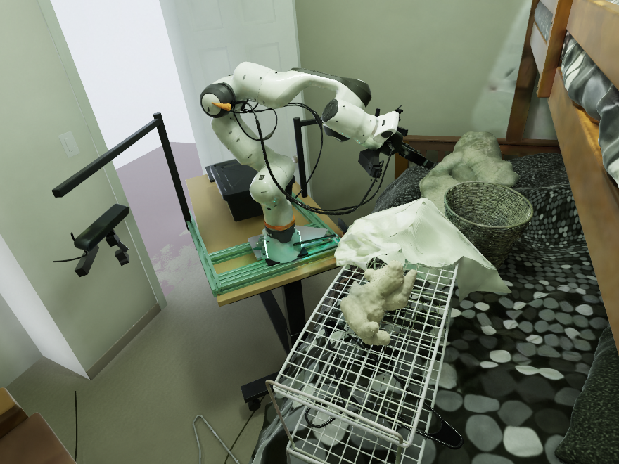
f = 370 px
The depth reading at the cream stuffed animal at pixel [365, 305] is 72 cm.
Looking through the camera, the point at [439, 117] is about 222 cm away.
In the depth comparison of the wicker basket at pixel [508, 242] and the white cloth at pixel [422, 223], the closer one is the white cloth.
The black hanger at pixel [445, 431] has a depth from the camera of 76 cm.
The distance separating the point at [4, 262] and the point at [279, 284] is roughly 135 cm.
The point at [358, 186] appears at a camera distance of 269 cm.
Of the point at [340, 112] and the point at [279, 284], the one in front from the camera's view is the point at [340, 112].
